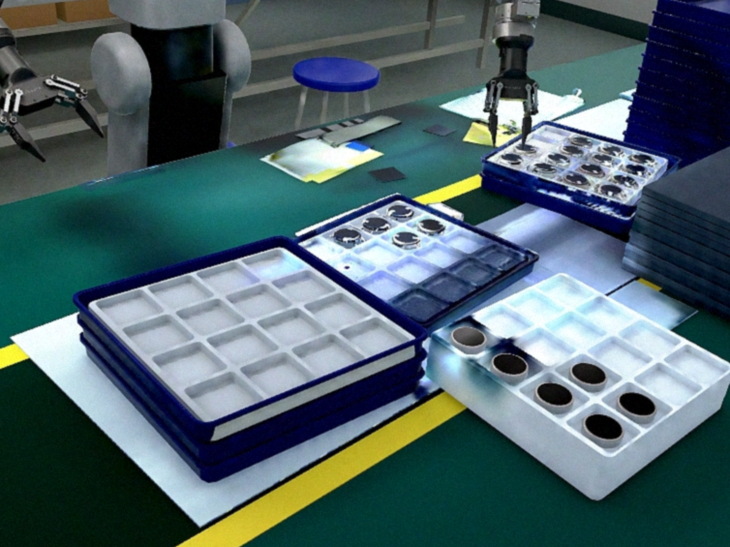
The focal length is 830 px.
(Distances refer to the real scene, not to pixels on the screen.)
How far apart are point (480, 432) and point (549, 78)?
143.4 centimetres

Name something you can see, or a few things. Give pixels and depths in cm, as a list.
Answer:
- blue tray [631, 210]: 138.1 cm
- white paper [315, 150]: 162.4 cm
- white board [53, 337]: 104.3 cm
- white compartment tray [562, 384]: 94.4 cm

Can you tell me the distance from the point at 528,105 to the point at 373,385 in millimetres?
756

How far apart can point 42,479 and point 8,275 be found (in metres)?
0.422

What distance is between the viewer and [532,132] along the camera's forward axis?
5.431 ft

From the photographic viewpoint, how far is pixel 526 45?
4.845 feet

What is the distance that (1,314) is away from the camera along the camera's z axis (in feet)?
3.551

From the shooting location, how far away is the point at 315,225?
4.442 feet

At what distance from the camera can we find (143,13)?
140.8 centimetres

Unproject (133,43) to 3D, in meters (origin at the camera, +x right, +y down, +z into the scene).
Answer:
(-0.403, -0.401, 1.436)

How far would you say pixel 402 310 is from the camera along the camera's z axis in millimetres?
1109

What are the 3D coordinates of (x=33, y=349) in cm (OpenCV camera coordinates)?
(-40.9, 9.3, 101.9)

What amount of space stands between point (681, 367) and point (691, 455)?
111 mm

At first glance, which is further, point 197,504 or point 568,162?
point 568,162

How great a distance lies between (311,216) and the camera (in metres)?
1.386

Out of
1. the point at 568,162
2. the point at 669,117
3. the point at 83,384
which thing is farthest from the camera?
the point at 669,117

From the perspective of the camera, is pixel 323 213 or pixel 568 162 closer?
pixel 323 213

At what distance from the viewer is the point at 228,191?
1446 millimetres
